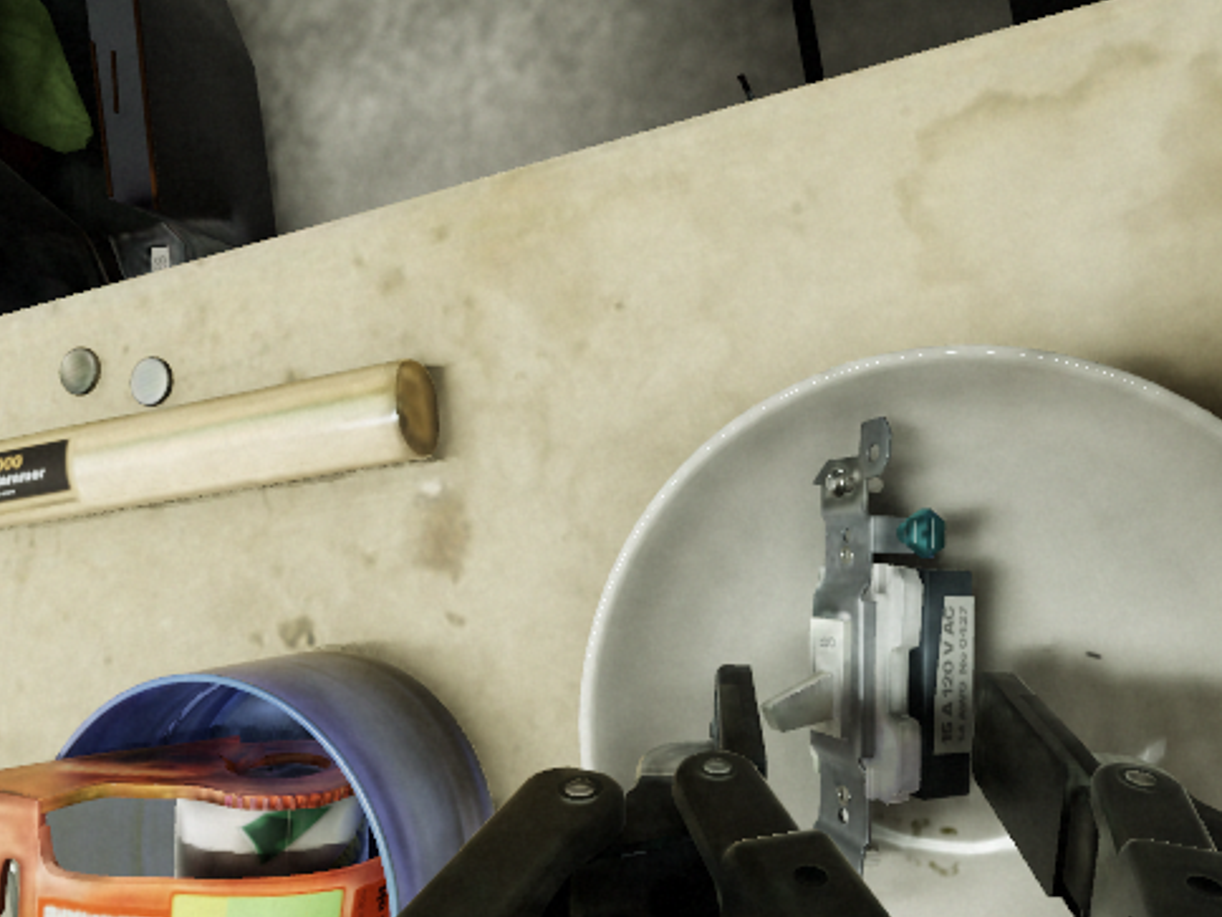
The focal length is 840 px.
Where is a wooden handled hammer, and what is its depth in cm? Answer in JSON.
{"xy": [170, 468], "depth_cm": 23.6}
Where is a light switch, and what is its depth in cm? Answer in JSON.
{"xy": [907, 663], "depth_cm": 16.7}
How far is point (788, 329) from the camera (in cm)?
21.4
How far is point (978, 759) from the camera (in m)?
0.16
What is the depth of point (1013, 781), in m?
0.14
